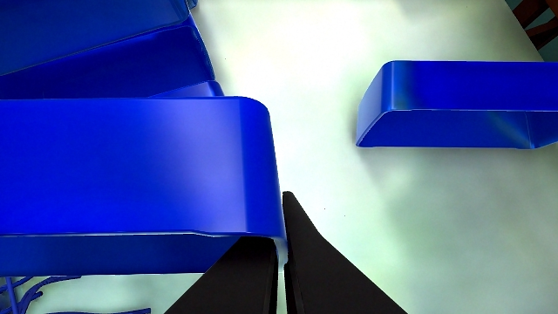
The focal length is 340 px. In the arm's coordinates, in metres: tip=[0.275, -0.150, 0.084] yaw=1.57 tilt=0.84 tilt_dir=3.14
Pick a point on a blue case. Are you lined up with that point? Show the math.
Blue case: pixel (452, 114)
Spot straight below the gripper: (278, 225)
Offset right in the picture ≈ 0.134 m
Offset up in the picture ≈ 0.082 m
Picture right, in the arm's axes = (cos(yaw), sin(yaw)) = (cos(1.57), sin(1.57)) = (0.001, 1.000)
Picture up, in the arm's axes = (-sin(yaw), cos(yaw)) = (-1.000, 0.001)
Move = offset right * picture right + offset up * picture up = 0.134 * (0.001, 1.000) + 0.082 * (-1.000, 0.001) = (-0.082, 0.134) m
Goal = tip + move = (0.275, -0.150) + (-0.082, 0.134) = (0.193, -0.016) m
Distance to move = sqrt((-0.082)^2 + 0.134^2) = 0.157 m
Lined up (within 0.02 m)? 0.157 >= 0.02, so no
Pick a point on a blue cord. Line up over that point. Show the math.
Blue cord: pixel (23, 310)
Spot straight below the gripper: (278, 225)
Offset right in the picture ≈ -0.174 m
Offset up in the picture ≈ -0.054 m
Picture right, in the arm's axes = (cos(yaw), sin(yaw)) = (cos(1.57), sin(1.57)) = (0.001, 1.000)
Picture up, in the arm's axes = (-sin(yaw), cos(yaw)) = (-1.000, 0.001)
Move = offset right * picture right + offset up * picture up = -0.174 * (0.001, 1.000) + (-0.054) * (-1.000, 0.001) = (0.054, -0.174) m
Goal = tip + move = (0.275, -0.150) + (0.054, -0.174) = (0.329, -0.324) m
Distance to move = sqrt(0.054^2 + (-0.174)^2) = 0.182 m
Lined up before the move (within 0.02 m)? 0.182 >= 0.02, so no
